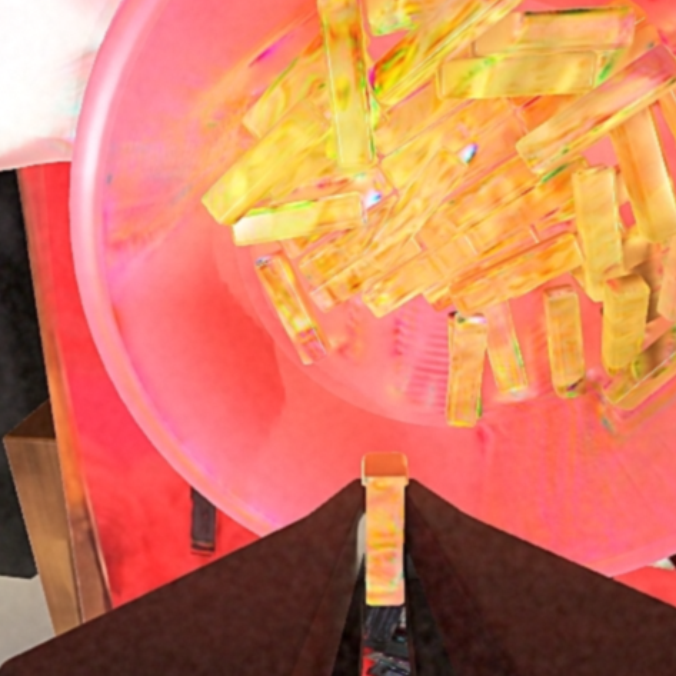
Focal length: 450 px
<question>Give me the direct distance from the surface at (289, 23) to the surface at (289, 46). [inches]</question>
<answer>0.3 inches</answer>
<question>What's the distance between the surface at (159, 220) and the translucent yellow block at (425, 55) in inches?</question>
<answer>2.8 inches</answer>
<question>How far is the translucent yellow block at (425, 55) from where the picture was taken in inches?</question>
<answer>3.5 inches</answer>
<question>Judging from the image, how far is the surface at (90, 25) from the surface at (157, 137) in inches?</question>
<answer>0.9 inches</answer>
